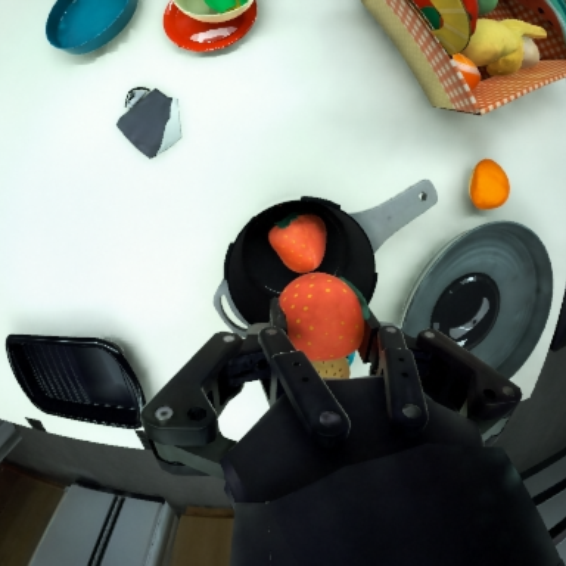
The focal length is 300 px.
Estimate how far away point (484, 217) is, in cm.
26.6
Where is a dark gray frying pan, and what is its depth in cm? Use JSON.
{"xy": [497, 242], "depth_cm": 26.6}
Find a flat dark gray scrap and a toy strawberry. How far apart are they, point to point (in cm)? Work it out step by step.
Flat dark gray scrap: at (151, 112), depth ~ 24.8 cm
Toy strawberry: at (311, 327), depth ~ 13.9 cm
Offset in the image plane ~ 23.2 cm
Depth offset = 24.8 - 13.9 = 10.9 cm
Total distance = sqrt(offset in the image plane**2 + depth offset**2) = sqrt(23.2**2 + 10.9**2) = 25.6 cm
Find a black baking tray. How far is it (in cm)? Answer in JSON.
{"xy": [89, 397], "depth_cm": 38.3}
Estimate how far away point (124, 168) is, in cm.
27.2
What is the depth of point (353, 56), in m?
0.222
